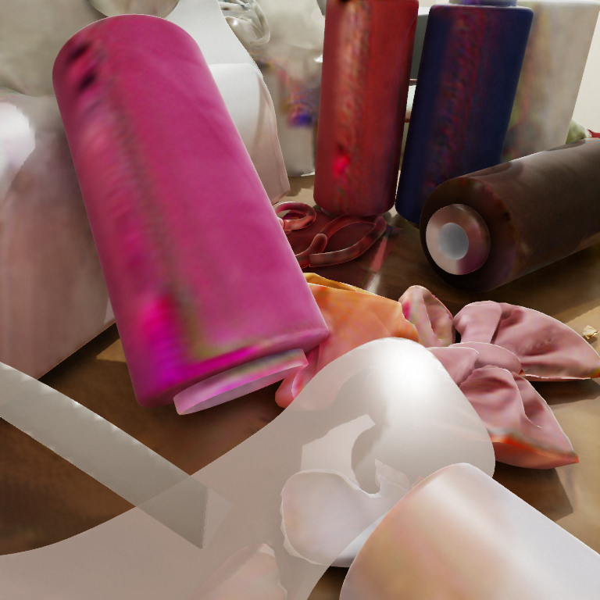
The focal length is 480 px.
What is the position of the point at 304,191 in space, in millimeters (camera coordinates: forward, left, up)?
(316, -3, 71)

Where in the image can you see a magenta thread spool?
(147, 120)

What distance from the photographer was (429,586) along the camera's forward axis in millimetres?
75

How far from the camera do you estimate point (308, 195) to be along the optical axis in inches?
12.17

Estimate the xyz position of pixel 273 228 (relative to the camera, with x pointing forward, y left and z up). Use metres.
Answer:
(0.133, 0.007, 0.020)

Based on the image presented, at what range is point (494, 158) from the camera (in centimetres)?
24.2

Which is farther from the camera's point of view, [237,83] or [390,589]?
[237,83]

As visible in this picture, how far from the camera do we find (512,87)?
0.739ft

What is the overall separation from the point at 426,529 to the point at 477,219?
14.0cm

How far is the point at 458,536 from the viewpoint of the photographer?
0.078 m

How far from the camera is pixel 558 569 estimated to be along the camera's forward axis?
72 millimetres

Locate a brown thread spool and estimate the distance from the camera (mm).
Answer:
(554, 212), 196 mm

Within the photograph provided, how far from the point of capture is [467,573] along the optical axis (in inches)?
2.90

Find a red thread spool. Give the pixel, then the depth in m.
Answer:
(355,182), 0.257 m

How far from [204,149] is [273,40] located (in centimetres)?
21.3

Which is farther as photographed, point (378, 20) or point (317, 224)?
point (317, 224)

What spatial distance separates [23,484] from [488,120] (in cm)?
23.2

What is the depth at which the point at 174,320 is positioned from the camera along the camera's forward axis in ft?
0.375

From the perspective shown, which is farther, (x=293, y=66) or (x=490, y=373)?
(x=293, y=66)
